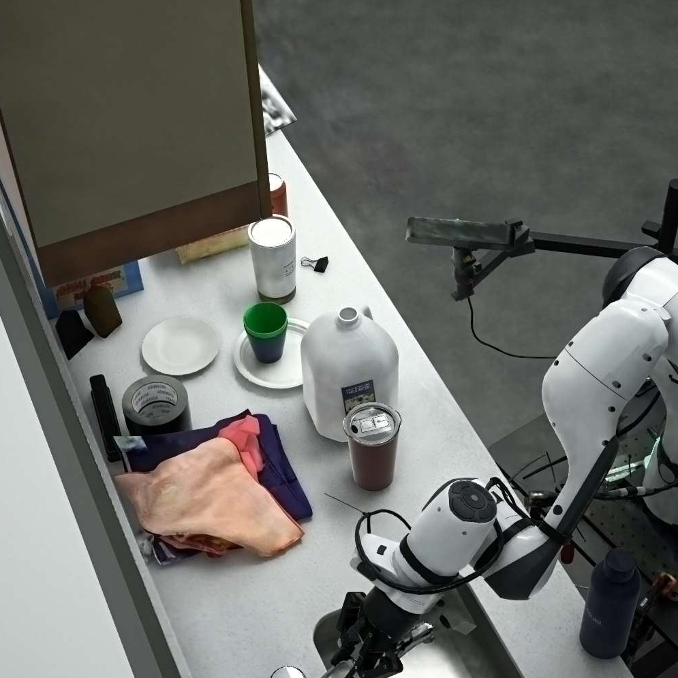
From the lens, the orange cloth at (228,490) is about 2.24 meters away.
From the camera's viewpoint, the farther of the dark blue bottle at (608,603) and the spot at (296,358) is the spot at (296,358).
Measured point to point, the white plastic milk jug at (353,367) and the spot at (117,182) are 0.56 meters apart.
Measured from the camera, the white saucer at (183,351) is 2.54 meters away.
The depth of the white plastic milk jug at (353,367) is 2.26 meters.
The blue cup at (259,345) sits 2.47 meters from the camera.
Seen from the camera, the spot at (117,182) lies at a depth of 1.89 meters.
